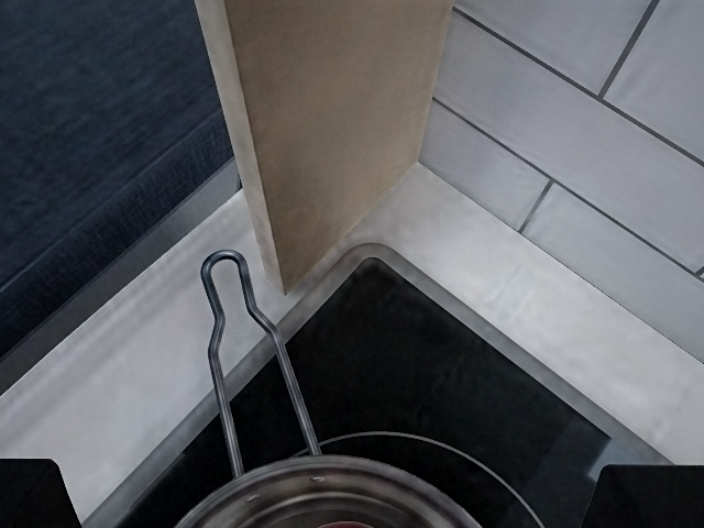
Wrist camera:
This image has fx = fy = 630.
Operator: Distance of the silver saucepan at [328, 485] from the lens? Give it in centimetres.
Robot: approx. 18.0 cm
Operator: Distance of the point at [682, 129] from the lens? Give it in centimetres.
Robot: approx. 14.9 cm
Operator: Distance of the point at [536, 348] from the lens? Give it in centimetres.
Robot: approx. 20.8 cm
